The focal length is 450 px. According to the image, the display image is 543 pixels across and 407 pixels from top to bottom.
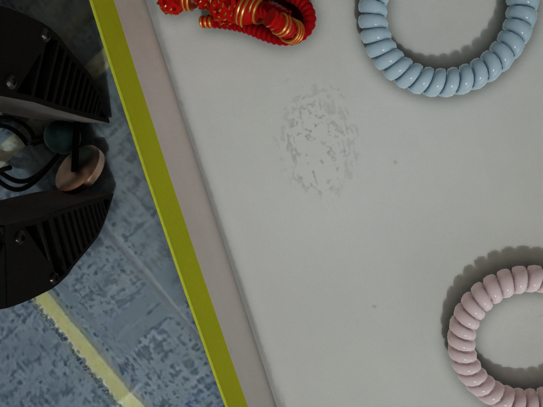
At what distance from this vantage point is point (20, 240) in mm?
121

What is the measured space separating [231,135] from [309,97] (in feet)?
0.10

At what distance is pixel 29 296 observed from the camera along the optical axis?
0.420 feet

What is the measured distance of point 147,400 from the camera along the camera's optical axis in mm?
191

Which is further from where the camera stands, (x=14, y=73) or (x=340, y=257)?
(x=340, y=257)

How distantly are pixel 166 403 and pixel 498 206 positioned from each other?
15.2cm

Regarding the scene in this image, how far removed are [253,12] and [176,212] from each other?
0.07 meters

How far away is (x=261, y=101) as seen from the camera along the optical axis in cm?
16.7

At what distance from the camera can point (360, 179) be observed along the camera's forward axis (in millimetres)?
166

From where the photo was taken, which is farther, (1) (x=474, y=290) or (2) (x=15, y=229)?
(1) (x=474, y=290)

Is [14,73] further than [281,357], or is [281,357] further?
[281,357]

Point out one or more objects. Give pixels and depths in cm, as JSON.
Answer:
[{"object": "black hair tie", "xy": [79, 170], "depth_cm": 17.0}, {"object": "blue spiral hair tie", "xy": [421, 82], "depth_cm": 14.9}, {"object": "pink spiral hair tie", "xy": [474, 299], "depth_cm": 15.8}]

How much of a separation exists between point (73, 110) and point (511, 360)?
178 mm

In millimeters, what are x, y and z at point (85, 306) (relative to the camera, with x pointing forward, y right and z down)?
(189, -78, 43)

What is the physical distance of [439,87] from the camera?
148mm

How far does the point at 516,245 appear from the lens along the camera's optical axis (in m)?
0.16

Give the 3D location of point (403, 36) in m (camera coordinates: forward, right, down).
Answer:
(0.157, 0.046, -0.058)

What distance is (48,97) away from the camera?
5.40 inches
